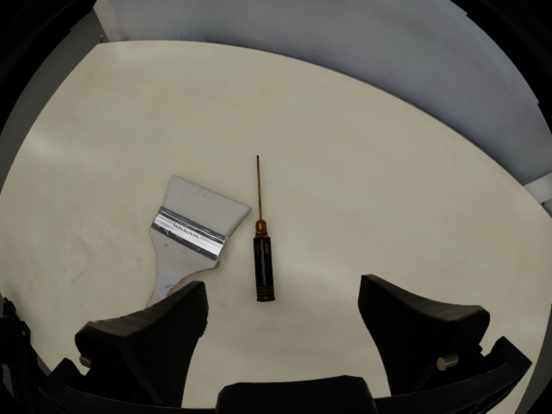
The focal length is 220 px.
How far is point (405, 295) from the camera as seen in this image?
0.253ft

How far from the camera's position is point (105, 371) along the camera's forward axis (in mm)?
42

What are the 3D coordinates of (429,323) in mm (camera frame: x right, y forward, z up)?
(48, 51, -36)

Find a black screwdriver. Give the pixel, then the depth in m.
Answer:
[261,235], 0.227 m

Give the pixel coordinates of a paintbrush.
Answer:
(186, 236)

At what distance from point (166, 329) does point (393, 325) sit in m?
0.089

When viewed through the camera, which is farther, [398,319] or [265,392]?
[398,319]

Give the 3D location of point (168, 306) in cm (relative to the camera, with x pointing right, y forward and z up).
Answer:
(-4.3, 7.7, -4.0)

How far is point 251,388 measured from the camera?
22 mm

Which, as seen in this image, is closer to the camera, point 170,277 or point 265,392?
point 265,392

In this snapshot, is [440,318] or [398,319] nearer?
[440,318]

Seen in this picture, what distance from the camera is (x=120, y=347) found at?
41 mm

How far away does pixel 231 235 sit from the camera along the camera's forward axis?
24.0 cm

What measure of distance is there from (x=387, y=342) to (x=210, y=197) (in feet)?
0.701

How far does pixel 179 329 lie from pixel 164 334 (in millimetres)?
14

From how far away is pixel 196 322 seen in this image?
0.313 feet

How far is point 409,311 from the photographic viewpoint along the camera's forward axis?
2.55 inches

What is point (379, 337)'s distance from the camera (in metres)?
0.084

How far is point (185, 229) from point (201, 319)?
0.469ft
